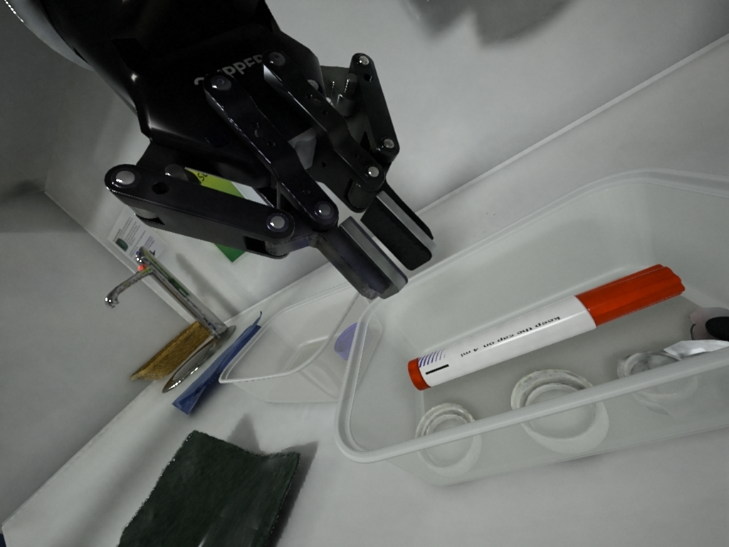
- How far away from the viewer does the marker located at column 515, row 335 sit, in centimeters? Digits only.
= 14.2
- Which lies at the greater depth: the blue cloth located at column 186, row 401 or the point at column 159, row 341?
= point at column 159, row 341
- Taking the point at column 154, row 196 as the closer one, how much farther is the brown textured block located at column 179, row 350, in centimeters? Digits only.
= 73.4
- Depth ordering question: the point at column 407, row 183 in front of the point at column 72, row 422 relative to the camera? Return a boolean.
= true
